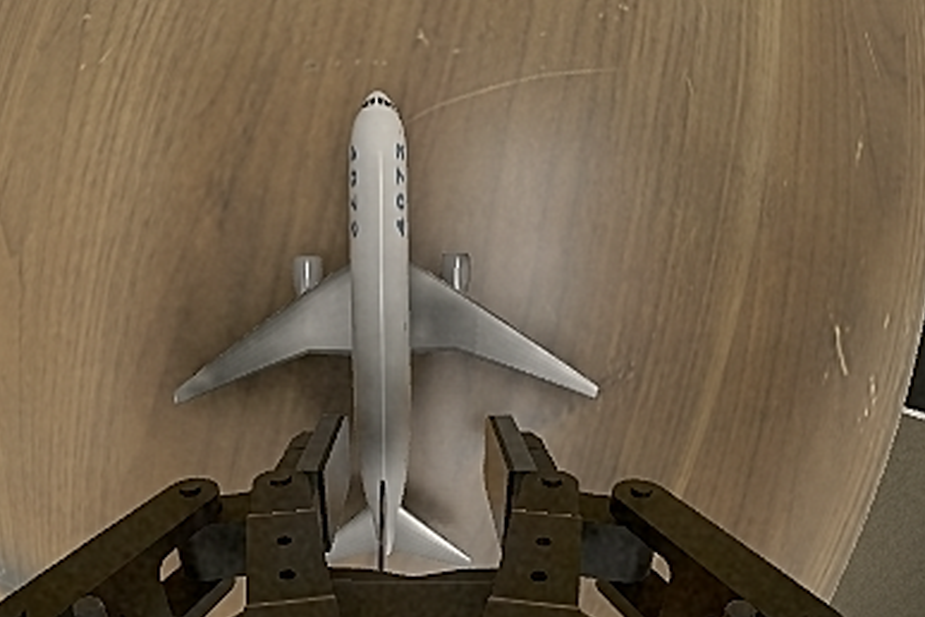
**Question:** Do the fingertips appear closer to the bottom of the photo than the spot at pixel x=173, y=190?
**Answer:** Yes.

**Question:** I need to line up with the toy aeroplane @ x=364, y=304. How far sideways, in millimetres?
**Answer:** Left 15 mm.

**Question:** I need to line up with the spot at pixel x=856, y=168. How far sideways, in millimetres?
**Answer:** Right 178 mm.

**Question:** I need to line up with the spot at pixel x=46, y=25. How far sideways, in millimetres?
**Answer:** Left 146 mm.

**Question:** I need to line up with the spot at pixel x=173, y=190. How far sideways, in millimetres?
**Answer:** Left 82 mm.

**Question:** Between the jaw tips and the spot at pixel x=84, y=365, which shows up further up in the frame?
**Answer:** The spot at pixel x=84, y=365.

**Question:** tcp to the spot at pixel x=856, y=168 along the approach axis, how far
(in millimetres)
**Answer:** Approx. 45 mm.

